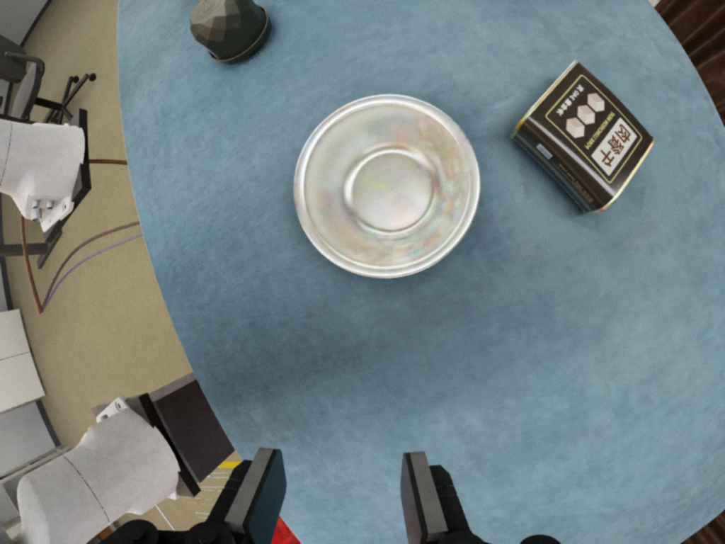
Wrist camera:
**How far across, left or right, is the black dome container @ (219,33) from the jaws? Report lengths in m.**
It comes to 0.133 m left.

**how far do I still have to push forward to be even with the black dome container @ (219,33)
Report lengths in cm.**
17.4 cm or so.

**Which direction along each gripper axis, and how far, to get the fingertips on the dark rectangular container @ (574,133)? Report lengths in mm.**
It's 160 mm right, 157 mm up and 109 mm forward in the gripper's frame.

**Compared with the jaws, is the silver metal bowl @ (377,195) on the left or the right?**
I'd say right.

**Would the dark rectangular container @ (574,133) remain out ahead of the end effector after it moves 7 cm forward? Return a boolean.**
True

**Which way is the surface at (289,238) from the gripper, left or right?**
It's left for the surface at (289,238).

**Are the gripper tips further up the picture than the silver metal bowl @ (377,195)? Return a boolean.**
False.

